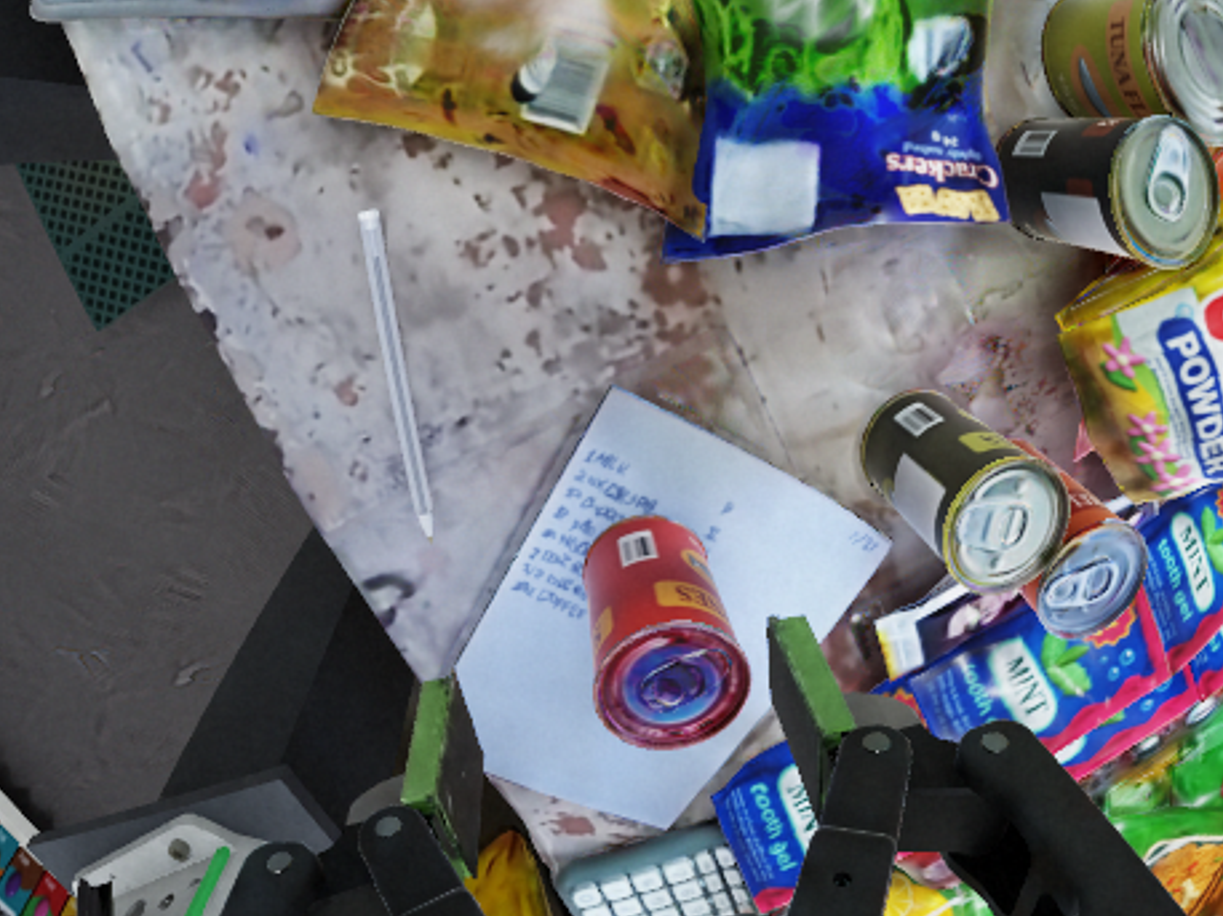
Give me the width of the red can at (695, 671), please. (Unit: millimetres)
approx. 50 mm

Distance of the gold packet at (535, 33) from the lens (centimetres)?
approx. 20 cm

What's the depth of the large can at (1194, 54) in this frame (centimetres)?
approx. 18 cm

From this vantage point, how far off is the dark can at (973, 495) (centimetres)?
approx. 24 cm

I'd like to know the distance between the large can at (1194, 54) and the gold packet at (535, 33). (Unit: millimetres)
approx. 242 mm

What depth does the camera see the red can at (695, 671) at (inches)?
approx. 10 in

